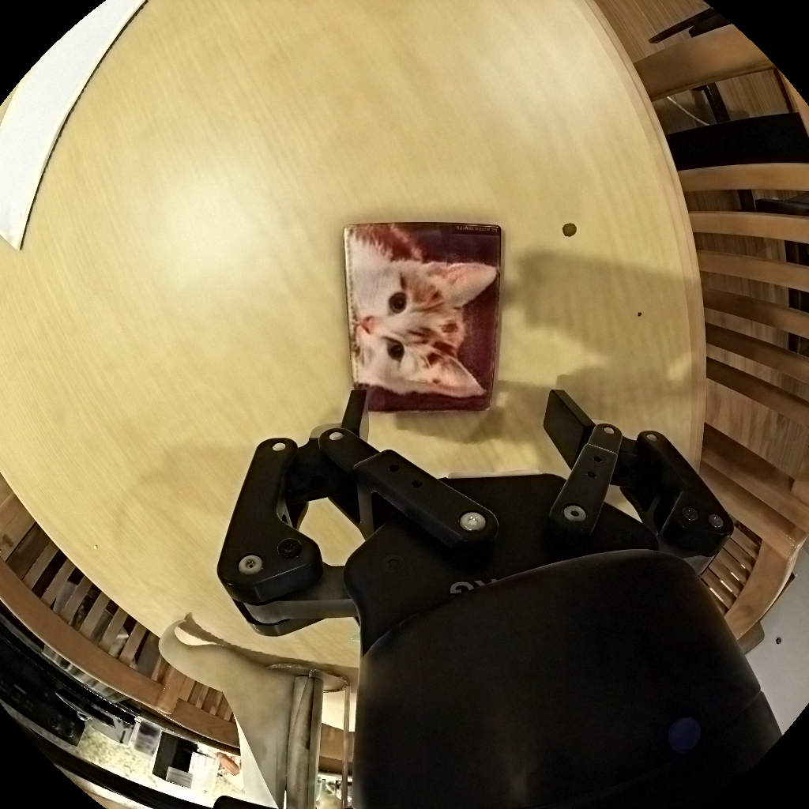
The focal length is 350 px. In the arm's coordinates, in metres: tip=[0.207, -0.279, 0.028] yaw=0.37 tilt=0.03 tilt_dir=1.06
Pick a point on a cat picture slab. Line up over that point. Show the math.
Cat picture slab: pixel (415, 334)
Spot straight below the gripper: (453, 386)
Error right in the picture ≈ -0.020 m
Error up in the picture ≈ 0.028 m
Picture right, in the arm's axes = (cos(yaw), sin(yaw)) = (cos(0.37), sin(0.37)) = (0.932, 0.362)
Picture up, in the arm's axes = (-sin(yaw), cos(yaw)) = (-0.362, 0.932)
Move = error right × picture right + error up × picture up = -0.020 × (0.932, 0.362) + 0.028 × (-0.362, 0.932) = (-0.029, 0.019) m
Goal = tip + move = (0.207, -0.279) + (-0.029, 0.019) = (0.178, -0.260) m
Distance to move = √((-0.029)² + 0.019²) = 0.035 m
Lined up to begin with (within 0.02 m)? 0.035 ≥ 0.02, so no
